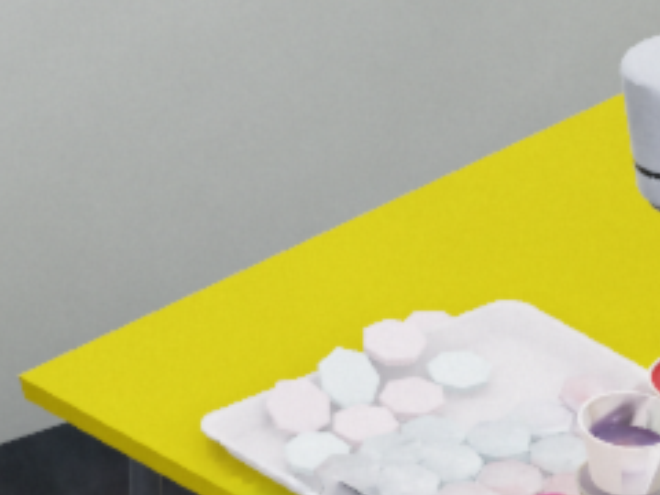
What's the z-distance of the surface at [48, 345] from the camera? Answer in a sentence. The surface at [48, 345] is at a depth of 547 cm.
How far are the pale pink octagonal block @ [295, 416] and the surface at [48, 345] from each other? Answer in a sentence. From the pale pink octagonal block @ [295, 416] to the surface at [48, 345] it is 161 cm.
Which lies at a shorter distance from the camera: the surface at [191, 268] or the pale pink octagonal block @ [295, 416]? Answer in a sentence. When the surface at [191, 268] and the pale pink octagonal block @ [295, 416] are compared by distance to the camera, the closer is the pale pink octagonal block @ [295, 416].
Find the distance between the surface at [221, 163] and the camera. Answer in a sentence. From the viewpoint of this photo, the surface at [221, 163] is 548 cm away.
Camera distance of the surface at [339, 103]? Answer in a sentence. The surface at [339, 103] sits 553 cm from the camera.
